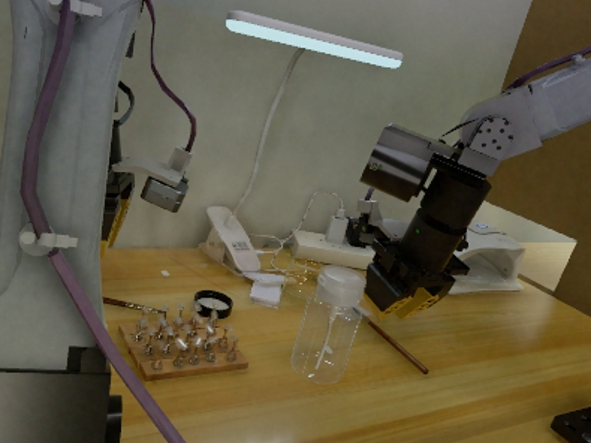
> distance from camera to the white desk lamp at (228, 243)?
75.2 centimetres or so.
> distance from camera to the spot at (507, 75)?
106.3 centimetres or so.
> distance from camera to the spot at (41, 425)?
21.2 centimetres or so.
